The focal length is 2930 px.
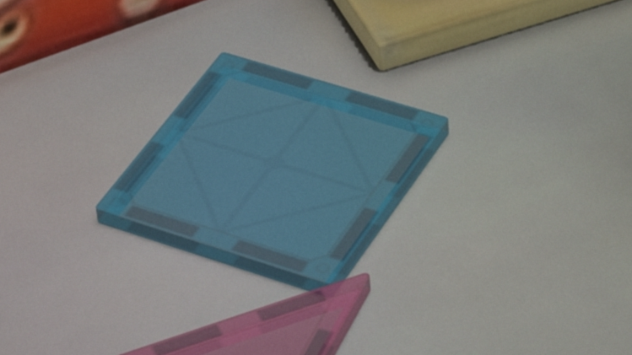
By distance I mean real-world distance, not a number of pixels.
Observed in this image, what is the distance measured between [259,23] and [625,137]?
0.121 m

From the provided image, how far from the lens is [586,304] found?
79.1 centimetres

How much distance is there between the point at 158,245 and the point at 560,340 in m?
0.118

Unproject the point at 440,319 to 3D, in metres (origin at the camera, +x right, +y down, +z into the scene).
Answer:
(0.033, 0.038, 0.790)

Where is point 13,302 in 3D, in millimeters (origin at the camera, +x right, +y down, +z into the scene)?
(-83, 34, 804)

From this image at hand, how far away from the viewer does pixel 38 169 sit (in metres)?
0.844

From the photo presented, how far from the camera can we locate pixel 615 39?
2.863ft

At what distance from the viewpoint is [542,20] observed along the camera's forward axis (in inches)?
34.60

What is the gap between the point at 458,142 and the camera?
33.17 inches

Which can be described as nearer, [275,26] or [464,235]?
[464,235]

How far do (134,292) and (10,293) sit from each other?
0.034m

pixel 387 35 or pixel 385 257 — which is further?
pixel 387 35

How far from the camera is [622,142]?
2.750 feet

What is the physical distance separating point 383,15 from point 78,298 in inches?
5.32

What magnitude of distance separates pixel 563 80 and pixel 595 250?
0.238ft

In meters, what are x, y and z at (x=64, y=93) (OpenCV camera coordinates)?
(-0.075, -0.025, 0.869)

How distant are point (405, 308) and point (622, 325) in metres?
0.058

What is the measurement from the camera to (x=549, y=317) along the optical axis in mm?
788

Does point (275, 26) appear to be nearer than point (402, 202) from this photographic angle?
No

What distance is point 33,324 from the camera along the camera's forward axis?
2.617 feet

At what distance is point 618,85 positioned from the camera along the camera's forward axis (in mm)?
857
